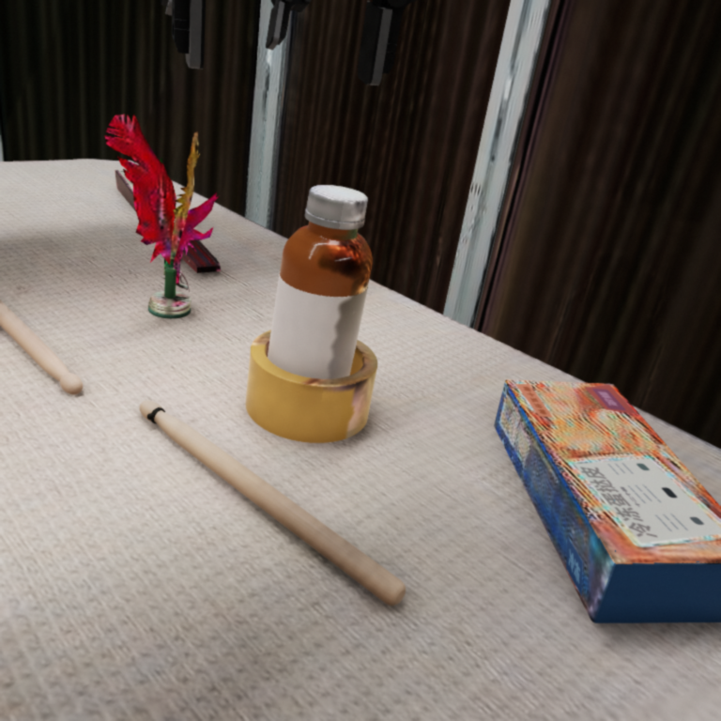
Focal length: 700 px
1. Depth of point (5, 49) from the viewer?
1.222 metres
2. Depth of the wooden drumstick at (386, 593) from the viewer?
0.376 metres
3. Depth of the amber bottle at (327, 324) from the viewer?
0.477 metres
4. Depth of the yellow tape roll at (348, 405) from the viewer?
0.501 metres
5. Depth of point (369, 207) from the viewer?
1.007 metres
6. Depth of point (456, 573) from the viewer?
0.410 metres
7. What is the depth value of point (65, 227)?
0.817 metres
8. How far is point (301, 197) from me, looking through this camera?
1.126 metres
